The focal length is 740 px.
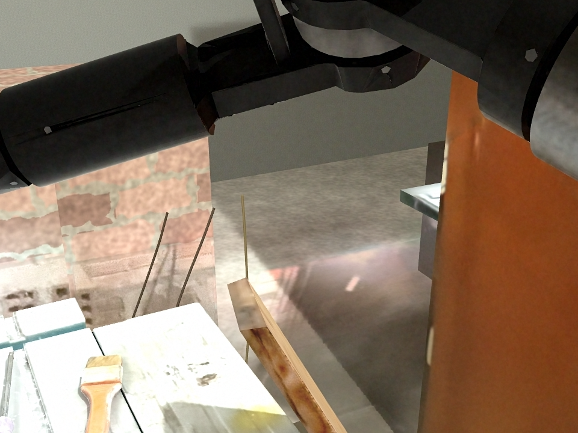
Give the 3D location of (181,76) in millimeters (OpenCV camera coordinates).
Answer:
(-59, -77, 411)

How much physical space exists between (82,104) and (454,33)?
21.0 centimetres

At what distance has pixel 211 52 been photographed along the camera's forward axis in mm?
444

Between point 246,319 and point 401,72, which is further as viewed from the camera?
point 246,319

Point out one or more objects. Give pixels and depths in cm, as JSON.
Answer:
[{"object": "wooden plank", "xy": [297, 394], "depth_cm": 67.9}, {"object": "purple handled screwdriver", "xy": [5, 424], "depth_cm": 77.7}, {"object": "orange handled paint brush", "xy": [105, 368], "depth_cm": 87.8}]

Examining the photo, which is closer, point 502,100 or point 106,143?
point 502,100

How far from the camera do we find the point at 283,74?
0.414m

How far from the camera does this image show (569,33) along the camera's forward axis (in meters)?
0.291

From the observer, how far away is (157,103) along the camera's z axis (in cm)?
41.4

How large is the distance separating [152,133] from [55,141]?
0.177 ft

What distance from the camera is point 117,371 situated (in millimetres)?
873

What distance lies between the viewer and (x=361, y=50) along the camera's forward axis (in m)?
0.387

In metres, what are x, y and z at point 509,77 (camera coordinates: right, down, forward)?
(0.089, -0.056, 0.296)

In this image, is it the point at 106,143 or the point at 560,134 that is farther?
the point at 106,143

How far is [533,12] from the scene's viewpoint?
0.287 metres

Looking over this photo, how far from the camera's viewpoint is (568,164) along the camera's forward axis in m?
0.294

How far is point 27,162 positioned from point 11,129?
20mm

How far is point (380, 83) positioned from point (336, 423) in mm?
446
